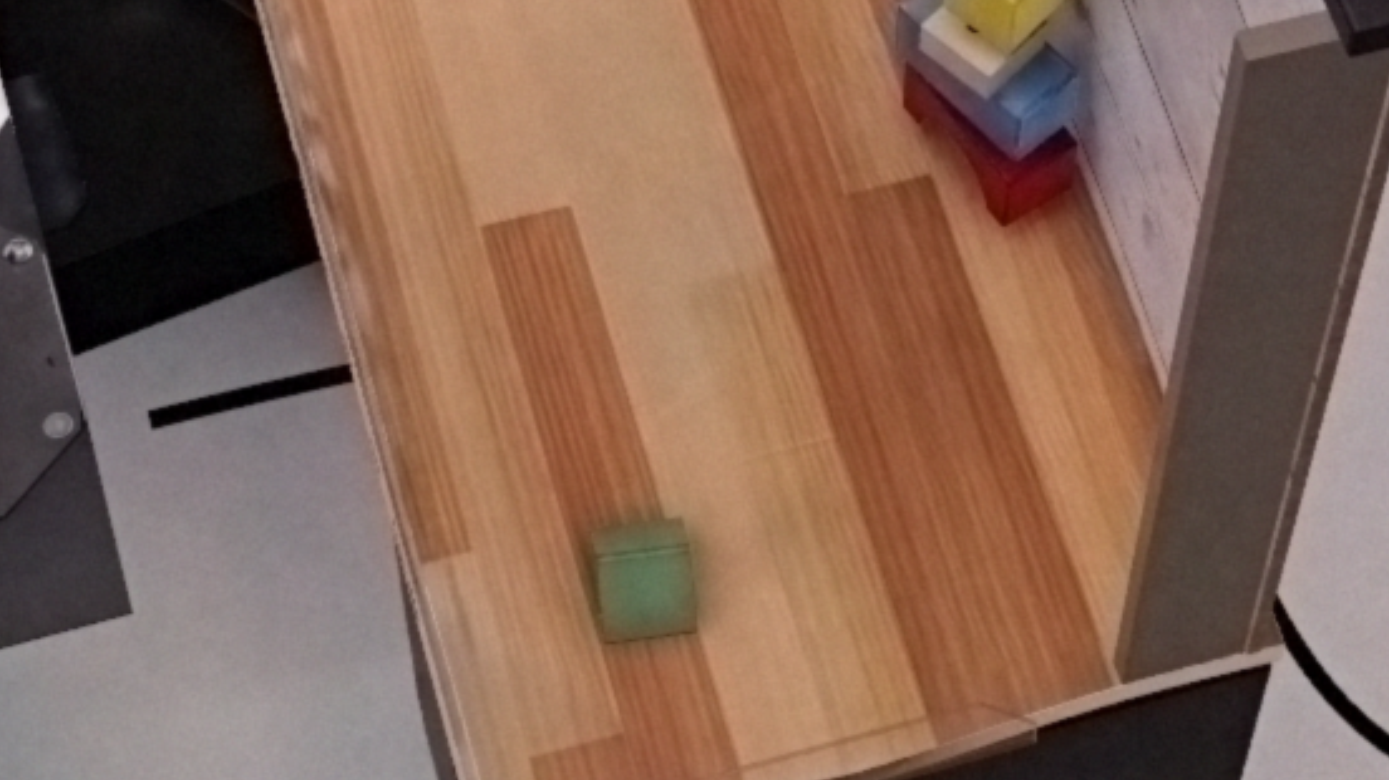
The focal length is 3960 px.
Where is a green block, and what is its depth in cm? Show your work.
Position in the image: (637, 585)
Opposite edges: (637, 523), (652, 638)
Size in the image = √((652 - 637)² + (638 - 523)²) = 116 px
Real size ≈ 3.8 cm
Depth = focal length · real size / size in the image = 3960 · 3.8 / 116 = 129.7 cm
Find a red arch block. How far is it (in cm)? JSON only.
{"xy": [1058, 152], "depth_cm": 131.3}
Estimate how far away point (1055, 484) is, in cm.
127.7
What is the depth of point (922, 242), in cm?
132.2
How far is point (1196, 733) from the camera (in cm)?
128.7
